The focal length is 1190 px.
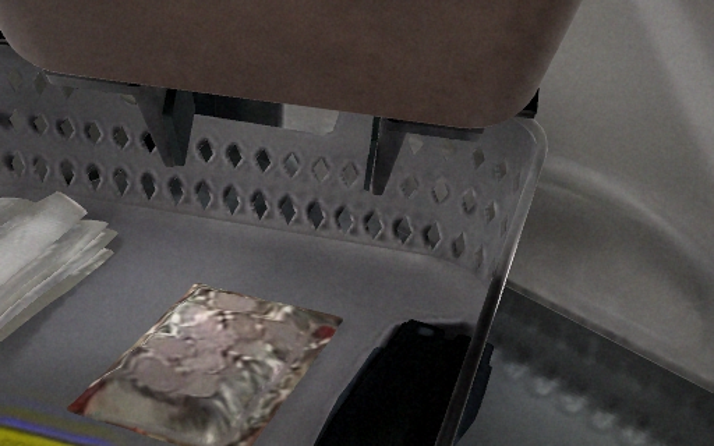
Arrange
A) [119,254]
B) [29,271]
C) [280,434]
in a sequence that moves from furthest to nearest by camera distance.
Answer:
[119,254]
[29,271]
[280,434]

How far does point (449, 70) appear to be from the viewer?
27.7cm

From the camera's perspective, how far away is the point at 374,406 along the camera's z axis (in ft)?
1.167

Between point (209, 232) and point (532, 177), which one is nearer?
point (532, 177)

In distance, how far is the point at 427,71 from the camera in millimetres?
280

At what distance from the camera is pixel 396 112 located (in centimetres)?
30.5

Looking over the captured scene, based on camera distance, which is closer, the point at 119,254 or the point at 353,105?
the point at 353,105

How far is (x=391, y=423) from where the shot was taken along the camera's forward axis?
34.9 centimetres

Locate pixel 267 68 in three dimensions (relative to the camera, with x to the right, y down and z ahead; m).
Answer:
(-0.022, -0.038, 0.290)

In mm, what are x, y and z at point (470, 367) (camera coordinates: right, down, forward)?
(27, 35, 286)

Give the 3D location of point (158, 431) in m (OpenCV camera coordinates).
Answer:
(-0.061, 0.064, 0.367)

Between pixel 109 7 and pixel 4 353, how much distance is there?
17.4cm

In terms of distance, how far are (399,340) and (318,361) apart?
0.109ft

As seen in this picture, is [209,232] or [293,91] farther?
[209,232]

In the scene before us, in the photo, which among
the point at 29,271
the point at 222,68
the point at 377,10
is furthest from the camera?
the point at 29,271

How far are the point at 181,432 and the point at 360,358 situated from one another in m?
0.073

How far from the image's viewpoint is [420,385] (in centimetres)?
36.7

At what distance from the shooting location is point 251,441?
1.198 ft

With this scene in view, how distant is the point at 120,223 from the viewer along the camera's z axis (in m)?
0.486

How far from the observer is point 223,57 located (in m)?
0.287

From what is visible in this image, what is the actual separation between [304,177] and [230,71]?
0.584 ft

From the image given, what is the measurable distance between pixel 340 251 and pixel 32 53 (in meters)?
0.197

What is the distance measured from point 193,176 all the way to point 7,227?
77 millimetres
